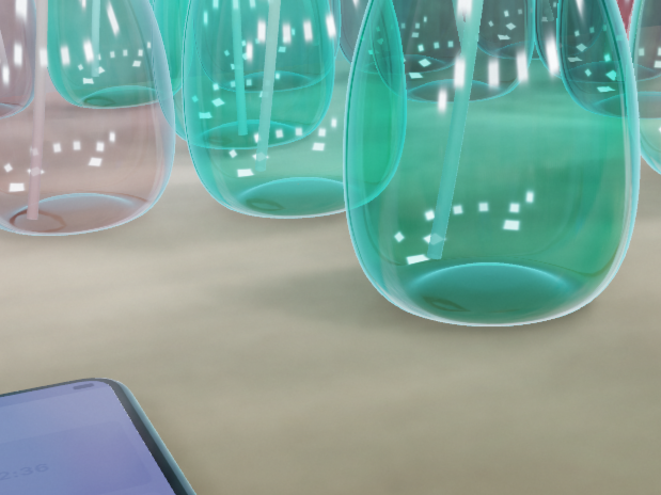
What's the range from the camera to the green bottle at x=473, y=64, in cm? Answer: 33.5 centimeters
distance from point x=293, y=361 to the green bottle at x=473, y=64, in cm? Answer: 9.4 centimeters
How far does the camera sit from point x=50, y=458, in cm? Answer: 27.7 centimeters
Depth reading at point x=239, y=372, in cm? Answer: 34.5 centimeters
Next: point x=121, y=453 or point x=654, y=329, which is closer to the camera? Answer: point x=121, y=453
